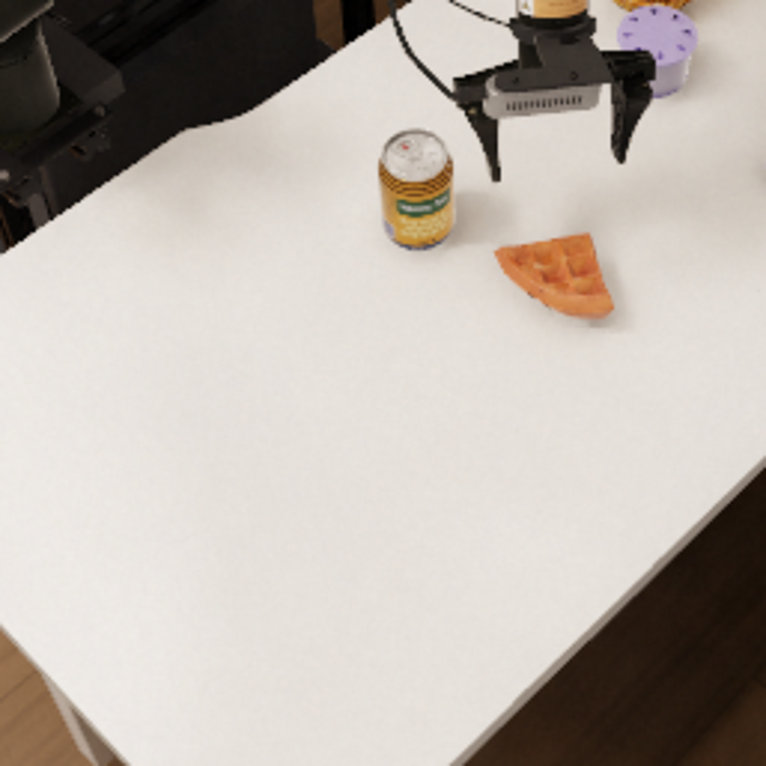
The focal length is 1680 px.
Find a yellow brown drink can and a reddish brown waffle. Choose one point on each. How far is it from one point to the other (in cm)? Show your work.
Yellow brown drink can: pixel (409, 213), depth: about 142.2 cm
Reddish brown waffle: pixel (582, 284), depth: about 140.6 cm
Offset in the image plane: about 15.8 cm
Depth offset = 142.2 - 140.6 = 1.6 cm
Total distance = sqrt(offset in the image plane^2 + depth offset^2) = sqrt(15.8^2 + 1.6^2) = 15.9 cm
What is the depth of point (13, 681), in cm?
201.2
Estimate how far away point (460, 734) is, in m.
1.202
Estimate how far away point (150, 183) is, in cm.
151.0
